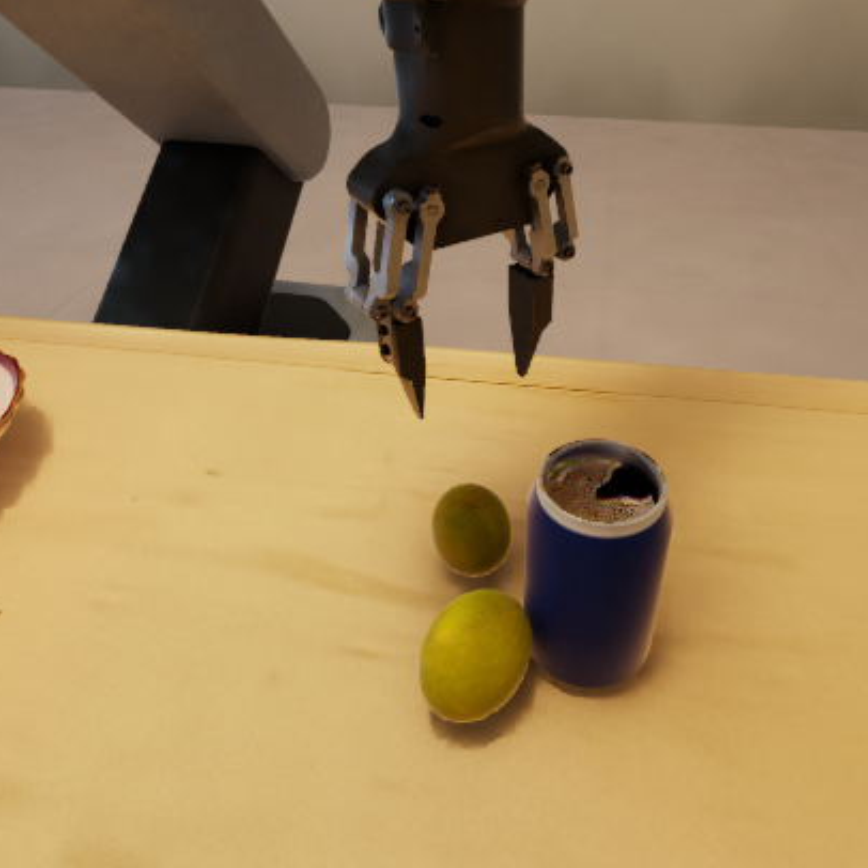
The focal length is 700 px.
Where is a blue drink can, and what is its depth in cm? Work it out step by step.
Position in the image: (586, 638)
Endpoints: (592, 688), (602, 438)
Size in the image = sqrt((602 - 592)^2 + (688 - 438)^2) = 250 px
Actual size ≈ 12.1 cm
Depth = focal length * actual size / size in the image = 700 * 12.1 / 250 = 33.9 cm
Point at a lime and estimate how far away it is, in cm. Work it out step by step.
Position in the image: (475, 627)
Endpoints: (427, 632), (522, 679)
Size in the image = sqrt((522 - 427)^2 + (679 - 632)^2) = 106 px
Actual size ≈ 4.9 cm
Depth = focal length * actual size / size in the image = 700 * 4.9 / 106 = 32.4 cm
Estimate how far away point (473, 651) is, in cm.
31.1
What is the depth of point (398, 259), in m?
0.27
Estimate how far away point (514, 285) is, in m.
0.34
